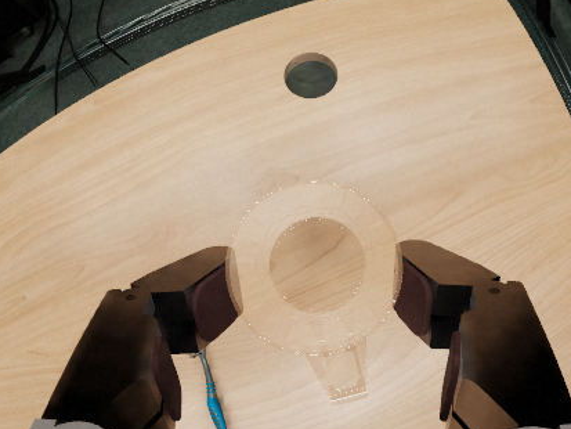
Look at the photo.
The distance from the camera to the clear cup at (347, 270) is 9.7 inches.
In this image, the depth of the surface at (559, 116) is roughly 11.7 inches.
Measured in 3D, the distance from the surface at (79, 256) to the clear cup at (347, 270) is 10.4 inches.
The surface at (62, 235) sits 13.3 inches from the camera.
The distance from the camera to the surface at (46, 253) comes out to 13.3 inches.
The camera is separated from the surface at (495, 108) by 12.0 inches.
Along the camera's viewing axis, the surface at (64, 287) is 13.0 inches out.
